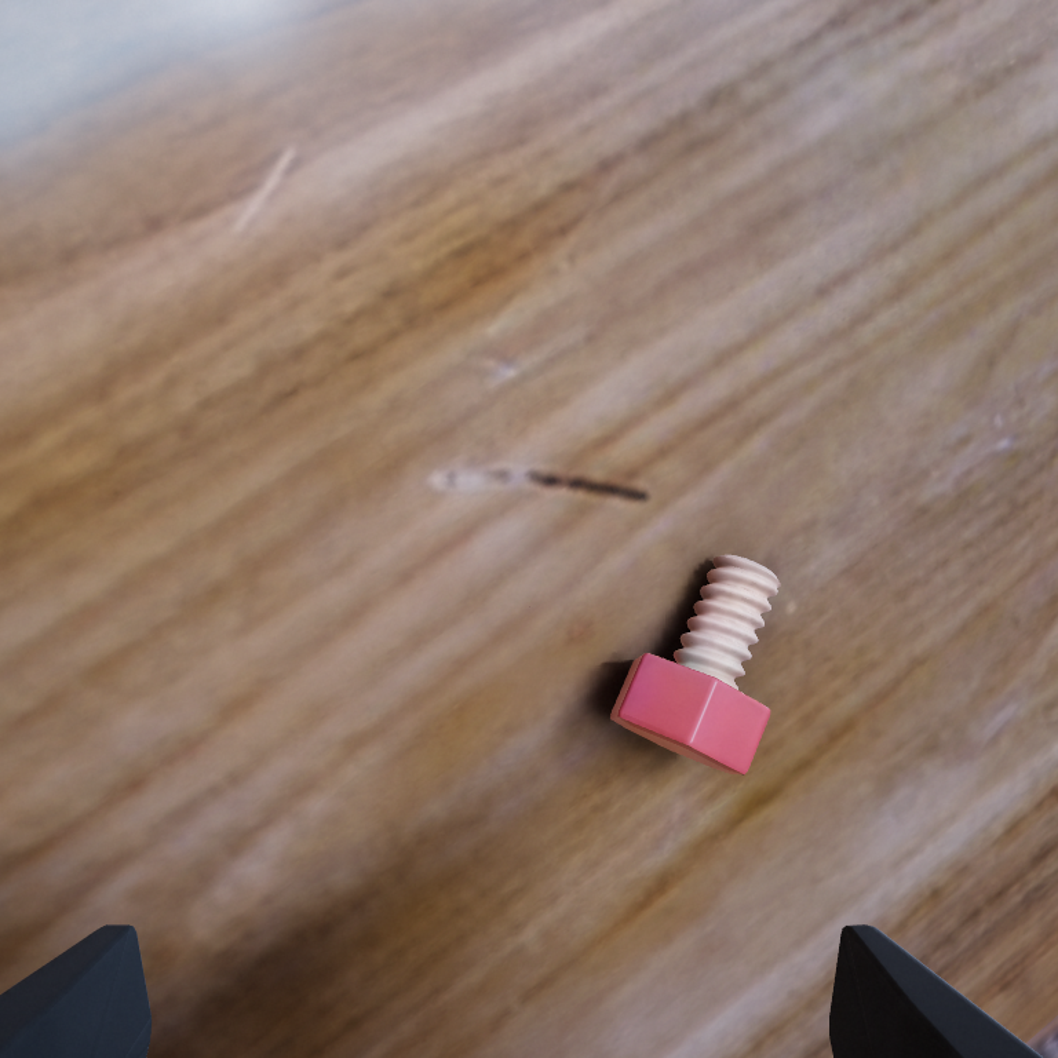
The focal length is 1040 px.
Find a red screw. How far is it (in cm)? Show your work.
Position in the image: (706, 725)
Edge pixels: (675, 752), (756, 562)
Span in the image = √((756 - 675)² + (752 - 562)²) = 207 px
Actual span ≈ 3.4 cm
Distance from the camera = focal length × actual span / span in the image = 1040 × 3.4 / 207 = 17.1 cm
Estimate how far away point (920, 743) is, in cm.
21.3
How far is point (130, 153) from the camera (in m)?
0.135
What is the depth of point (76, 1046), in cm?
8.8
